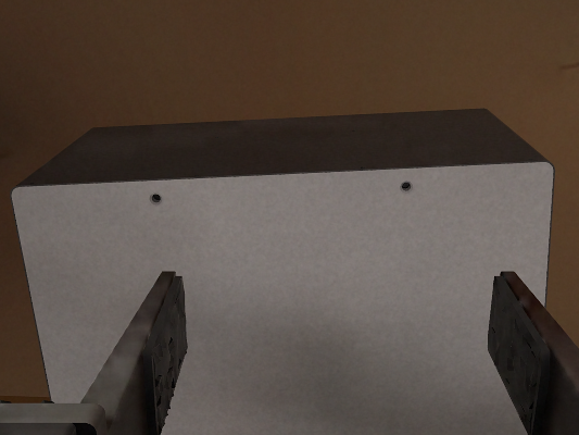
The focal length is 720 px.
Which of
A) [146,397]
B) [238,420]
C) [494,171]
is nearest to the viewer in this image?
[146,397]

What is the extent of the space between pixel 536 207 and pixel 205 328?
0.364 m

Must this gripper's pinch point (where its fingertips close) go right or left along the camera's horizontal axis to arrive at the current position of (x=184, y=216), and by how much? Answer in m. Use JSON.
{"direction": "left", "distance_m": 0.120}

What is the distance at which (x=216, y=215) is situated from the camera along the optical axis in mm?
727

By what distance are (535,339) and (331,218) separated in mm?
559

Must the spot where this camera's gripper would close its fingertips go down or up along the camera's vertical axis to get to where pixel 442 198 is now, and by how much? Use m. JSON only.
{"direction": "up", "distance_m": 0.046}

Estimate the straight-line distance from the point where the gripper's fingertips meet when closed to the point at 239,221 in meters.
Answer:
0.526

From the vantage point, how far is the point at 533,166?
701 millimetres

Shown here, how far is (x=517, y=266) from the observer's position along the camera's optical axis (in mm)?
737

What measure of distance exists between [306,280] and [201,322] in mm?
122

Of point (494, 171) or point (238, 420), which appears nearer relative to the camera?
point (494, 171)

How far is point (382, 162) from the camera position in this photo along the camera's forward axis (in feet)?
2.378

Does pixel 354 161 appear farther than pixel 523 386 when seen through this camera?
Yes

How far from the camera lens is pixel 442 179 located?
27.88 inches

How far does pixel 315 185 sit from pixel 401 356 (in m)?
0.214

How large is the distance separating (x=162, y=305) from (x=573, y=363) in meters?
0.099

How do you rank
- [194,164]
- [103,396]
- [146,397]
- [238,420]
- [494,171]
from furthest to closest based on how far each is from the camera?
[238,420] > [194,164] > [494,171] > [146,397] > [103,396]

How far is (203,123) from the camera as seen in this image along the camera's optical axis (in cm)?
95.8

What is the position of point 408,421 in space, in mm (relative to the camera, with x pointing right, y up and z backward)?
(133, -228, -803)

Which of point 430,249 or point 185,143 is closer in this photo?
point 430,249

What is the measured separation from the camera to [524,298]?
0.186 metres

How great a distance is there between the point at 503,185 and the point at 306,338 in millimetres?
259

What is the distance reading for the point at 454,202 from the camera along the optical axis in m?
0.716

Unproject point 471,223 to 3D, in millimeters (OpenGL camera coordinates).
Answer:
(184, -6, -722)

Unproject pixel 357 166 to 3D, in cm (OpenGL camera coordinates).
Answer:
(6.8, 5.0, -71.5)

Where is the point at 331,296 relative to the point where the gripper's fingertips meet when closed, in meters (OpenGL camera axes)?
(0.030, -0.055, -0.546)

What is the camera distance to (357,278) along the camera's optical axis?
0.746 m
